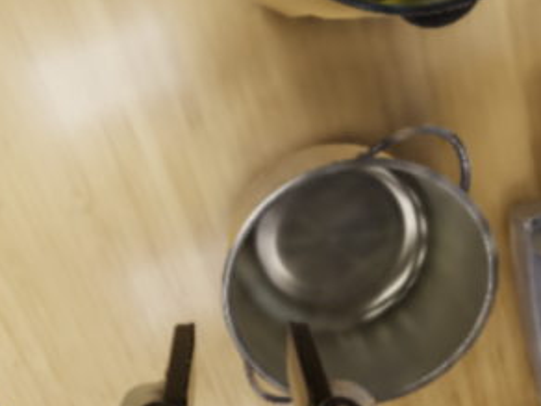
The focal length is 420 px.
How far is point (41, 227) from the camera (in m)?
0.232
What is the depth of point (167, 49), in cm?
21.0
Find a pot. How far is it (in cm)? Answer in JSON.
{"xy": [415, 253], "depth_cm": 23.5}
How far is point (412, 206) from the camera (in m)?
0.229
